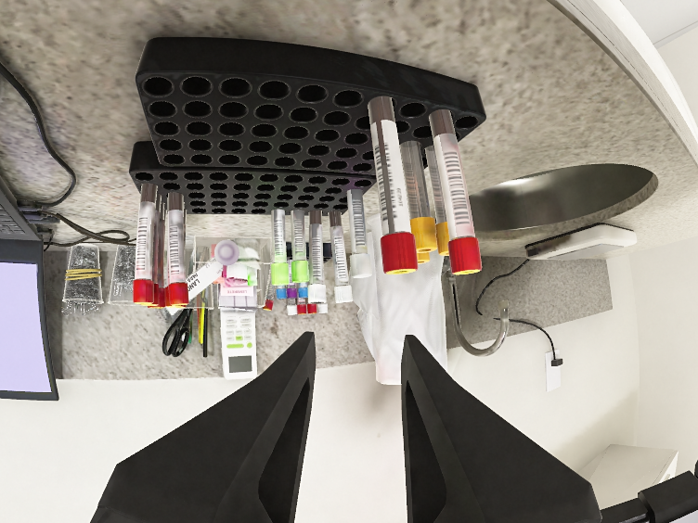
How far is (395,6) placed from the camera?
0.400 ft

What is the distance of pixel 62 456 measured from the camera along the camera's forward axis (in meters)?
0.37

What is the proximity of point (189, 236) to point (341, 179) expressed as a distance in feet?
0.91

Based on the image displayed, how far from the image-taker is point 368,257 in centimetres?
26.6

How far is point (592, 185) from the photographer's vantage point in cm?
52.5

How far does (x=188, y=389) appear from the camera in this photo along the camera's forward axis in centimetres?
49.1

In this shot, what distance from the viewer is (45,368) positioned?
1.130 feet

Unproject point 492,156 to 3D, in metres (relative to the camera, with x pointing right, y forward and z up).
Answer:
(0.123, 0.273, 0.091)

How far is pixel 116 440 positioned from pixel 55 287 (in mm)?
263

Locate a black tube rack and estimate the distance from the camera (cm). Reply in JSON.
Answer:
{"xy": [316, 117], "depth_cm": 17.0}

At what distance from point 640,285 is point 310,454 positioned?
1560 millimetres

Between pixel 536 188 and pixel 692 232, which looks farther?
pixel 692 232

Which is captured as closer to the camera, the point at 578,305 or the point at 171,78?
the point at 171,78

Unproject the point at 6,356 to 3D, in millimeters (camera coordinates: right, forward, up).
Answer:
(-479, 304, -133)

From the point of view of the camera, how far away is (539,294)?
33.63 inches

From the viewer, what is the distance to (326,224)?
446 millimetres

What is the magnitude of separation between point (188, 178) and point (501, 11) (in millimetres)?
217

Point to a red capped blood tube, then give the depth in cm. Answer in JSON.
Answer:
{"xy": [174, 235], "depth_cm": 23.6}
